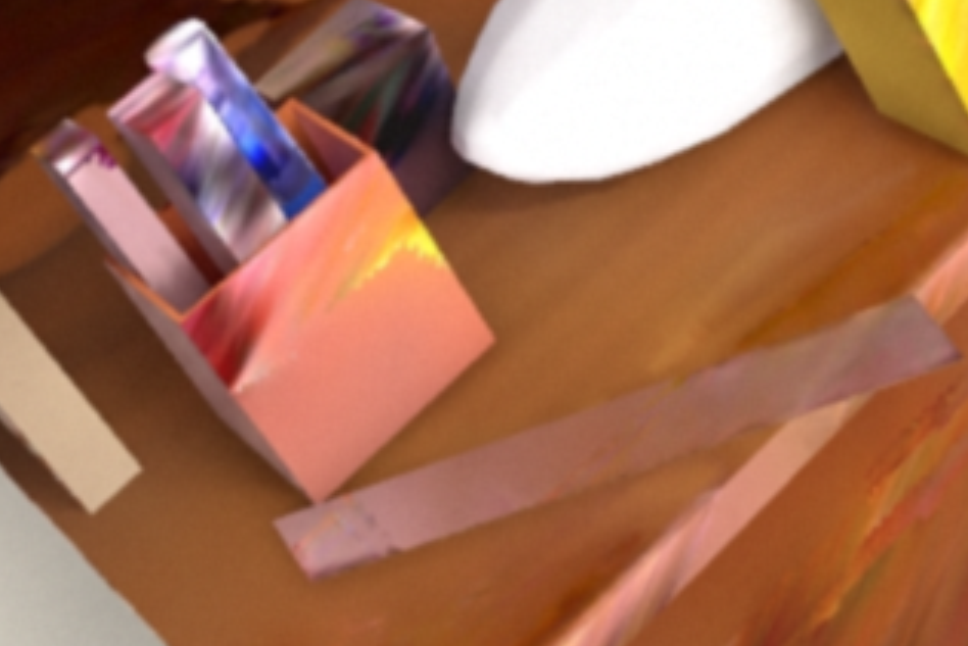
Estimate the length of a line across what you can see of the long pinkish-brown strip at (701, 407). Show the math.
Physical size ≈ 21.8 cm
Opposite edges: (291, 548), (939, 326)
Size in pixels = √((939 - 291)² + (548 - 326)²) = 685 px
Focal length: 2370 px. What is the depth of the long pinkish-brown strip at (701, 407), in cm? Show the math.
Depth = focal length × physical size / size in pixels = 2370 × 21.8 / 685 = 75.4 cm
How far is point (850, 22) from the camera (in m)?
0.781
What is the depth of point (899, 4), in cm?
74.5
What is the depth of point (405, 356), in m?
0.773
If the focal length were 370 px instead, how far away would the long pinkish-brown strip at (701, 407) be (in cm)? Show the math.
Depth = focal length × physical size / size in pixels = 370 × 21.8 / 685 = 11.8 cm
